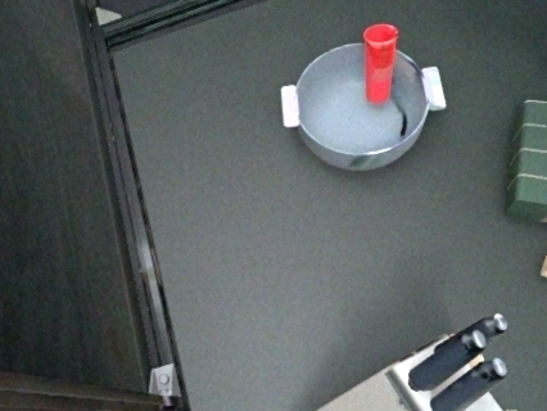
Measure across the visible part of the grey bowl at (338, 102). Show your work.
Actual span ~ 12.3 cm
Edges: (318, 56), (411, 146)
Span in the image = sqrt((411 - 318)**2 + (146 - 56)**2) = 129 px
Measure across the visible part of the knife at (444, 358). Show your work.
Actual span ~ 1.7 cm
Edges: (438, 349), (455, 373)
Span in the image = sqrt((455 - 438)**2 + (373 - 349)**2) = 29 px
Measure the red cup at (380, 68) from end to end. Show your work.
Actual span ~ 7.2 cm
Edges: (380, 24), (380, 102)
Span in the image = 102 - 24 = 78 px
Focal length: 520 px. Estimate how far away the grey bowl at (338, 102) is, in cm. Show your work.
Distance from the camera = focal length * actual span / span in the image = 520 * 12.3 / 129 = 49.6 cm
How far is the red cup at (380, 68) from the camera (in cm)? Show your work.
Distance from the camera = focal length * actual span / span in the image = 520 * 7.2 / 78 = 48.0 cm
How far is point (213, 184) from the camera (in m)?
0.53
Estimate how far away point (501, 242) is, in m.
0.45
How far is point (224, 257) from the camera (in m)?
0.49
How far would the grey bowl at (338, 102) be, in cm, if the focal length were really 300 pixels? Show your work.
Distance from the camera = focal length * actual span / span in the image = 300 * 12.3 / 129 = 28.6 cm
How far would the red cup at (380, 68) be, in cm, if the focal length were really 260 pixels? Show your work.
Distance from the camera = focal length * actual span / span in the image = 260 * 7.2 / 78 = 24.0 cm
